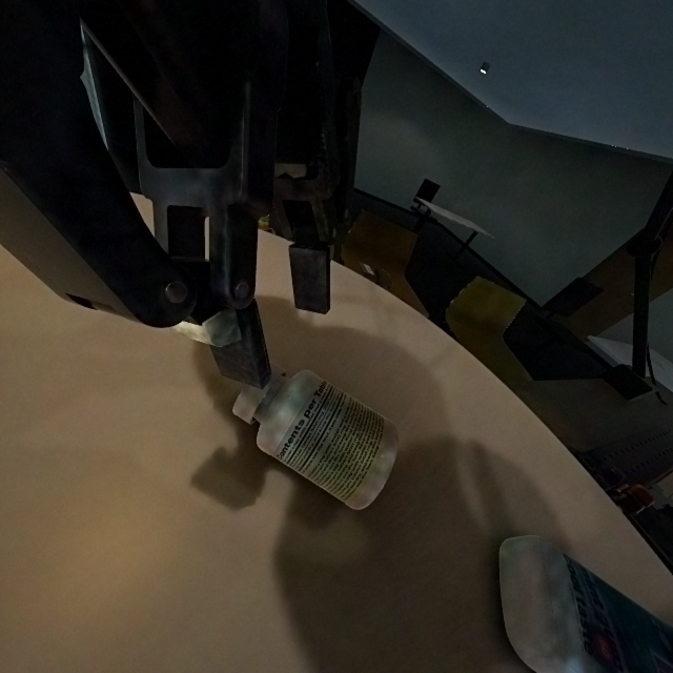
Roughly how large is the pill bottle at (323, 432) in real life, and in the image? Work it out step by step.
Actual size ≈ 8.1 cm
Edges: (265, 395), (389, 475)
Size in the image = √((389 - 265)² + (475 - 395)²) = 148 px
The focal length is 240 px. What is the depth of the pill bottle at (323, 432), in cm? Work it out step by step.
Distance from the camera = focal length · actual size / size in the image = 240 · 8.1 / 148 = 13.1 cm
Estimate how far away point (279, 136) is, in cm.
6.9
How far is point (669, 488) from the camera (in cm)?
34.6
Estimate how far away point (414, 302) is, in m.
1.207
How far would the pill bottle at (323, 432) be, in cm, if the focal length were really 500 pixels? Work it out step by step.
Distance from the camera = focal length · actual size / size in the image = 500 · 8.1 / 148 = 27.4 cm
